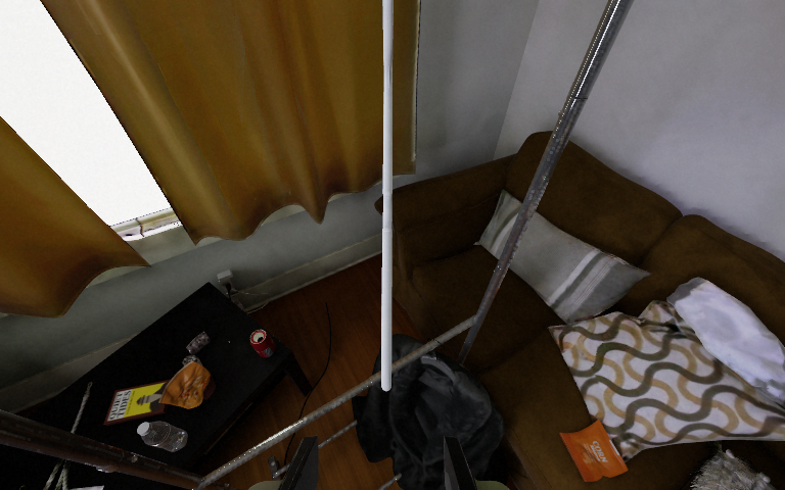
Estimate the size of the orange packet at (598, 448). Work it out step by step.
Actual size ~ 12.7 cm
Edge pixels: (574, 461), (612, 442)
Size in pixels = sqrt((612 - 574)**2 + (461 - 442)**2) = 42 px
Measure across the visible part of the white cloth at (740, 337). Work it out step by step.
Actual size ~ 16.1 cm
Edge pixels: (717, 359), (760, 319)
Size in pixels = sqrt((760 - 717)**2 + (359 - 319)**2) = 59 px
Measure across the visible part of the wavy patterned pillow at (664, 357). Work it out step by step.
Actual size ~ 42.8 cm
Edge pixels: (656, 300), (677, 443)
Size in pixels = sqrt((677 - 656)**2 + (443 - 300)**2) = 145 px
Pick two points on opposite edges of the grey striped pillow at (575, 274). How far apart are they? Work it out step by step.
Actual size ~ 30.6 cm
Edge pixels: (555, 313), (592, 245)
Size in pixels = sqrt((592 - 555)**2 + (313 - 245)**2) = 77 px
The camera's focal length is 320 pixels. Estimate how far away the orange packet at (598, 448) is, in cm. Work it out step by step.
Distance from the camera = focal length * actual size / size in pixels = 320 * 12.7 / 42 = 96.8 cm
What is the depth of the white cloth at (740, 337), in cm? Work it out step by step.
Distance from the camera = focal length * actual size / size in pixels = 320 * 16.1 / 59 = 87.3 cm
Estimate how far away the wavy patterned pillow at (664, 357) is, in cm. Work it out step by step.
Distance from the camera = focal length * actual size / size in pixels = 320 * 42.8 / 145 = 94.5 cm
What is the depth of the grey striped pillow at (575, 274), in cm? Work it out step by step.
Distance from the camera = focal length * actual size / size in pixels = 320 * 30.6 / 77 = 127.2 cm
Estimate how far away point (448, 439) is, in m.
0.14
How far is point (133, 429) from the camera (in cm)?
103.2
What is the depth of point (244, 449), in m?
1.37
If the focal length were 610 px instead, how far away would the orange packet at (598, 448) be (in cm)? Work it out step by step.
Distance from the camera = focal length * actual size / size in pixels = 610 * 12.7 / 42 = 184.5 cm
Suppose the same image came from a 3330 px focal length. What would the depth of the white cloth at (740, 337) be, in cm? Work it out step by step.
Distance from the camera = focal length * actual size / size in pixels = 3330 * 16.1 / 59 = 908.7 cm
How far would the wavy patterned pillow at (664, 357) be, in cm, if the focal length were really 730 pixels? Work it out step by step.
Distance from the camera = focal length * actual size / size in pixels = 730 * 42.8 / 145 = 215.5 cm
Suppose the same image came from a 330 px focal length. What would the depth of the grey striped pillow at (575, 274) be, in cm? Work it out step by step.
Distance from the camera = focal length * actual size / size in pixels = 330 * 30.6 / 77 = 131.1 cm
